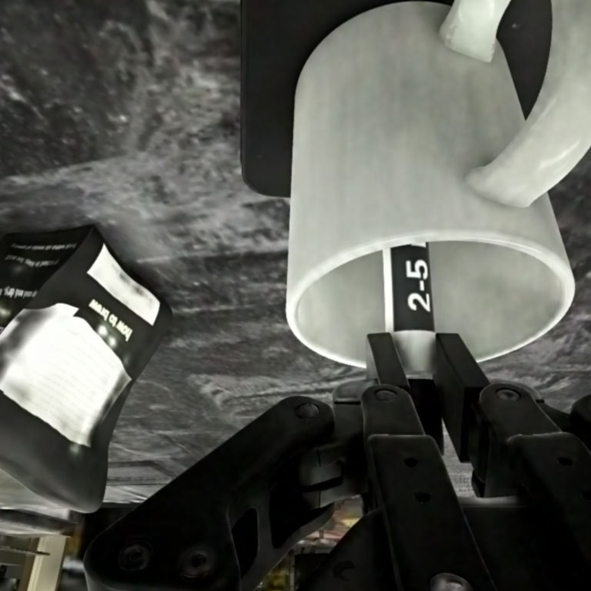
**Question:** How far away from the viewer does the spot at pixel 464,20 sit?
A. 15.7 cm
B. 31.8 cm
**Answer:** A

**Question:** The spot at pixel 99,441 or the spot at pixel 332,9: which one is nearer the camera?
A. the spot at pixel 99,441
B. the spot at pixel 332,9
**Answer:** B

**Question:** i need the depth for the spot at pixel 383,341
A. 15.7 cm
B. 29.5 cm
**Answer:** A

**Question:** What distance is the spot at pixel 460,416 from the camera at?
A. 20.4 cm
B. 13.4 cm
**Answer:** B

